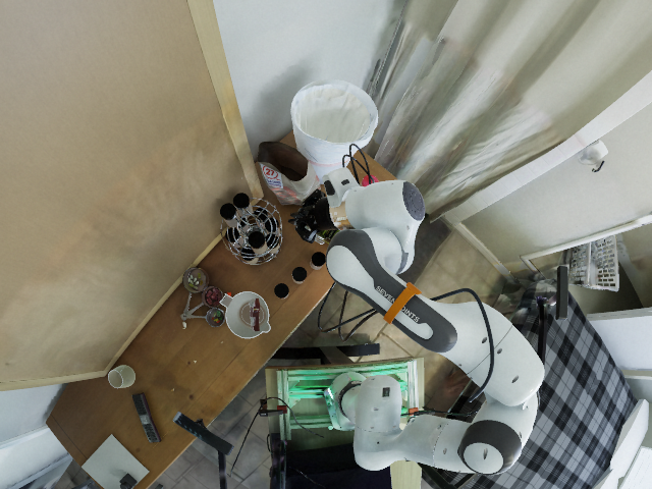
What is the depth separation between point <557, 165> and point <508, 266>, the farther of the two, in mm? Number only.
859

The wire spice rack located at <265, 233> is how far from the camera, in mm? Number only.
941

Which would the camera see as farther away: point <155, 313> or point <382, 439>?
point <155, 313>

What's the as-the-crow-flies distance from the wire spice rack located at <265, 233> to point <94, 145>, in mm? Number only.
640

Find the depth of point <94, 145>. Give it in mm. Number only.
331

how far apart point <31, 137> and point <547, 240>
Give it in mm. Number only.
2116

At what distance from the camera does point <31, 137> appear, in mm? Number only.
223

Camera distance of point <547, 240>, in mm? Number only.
1438

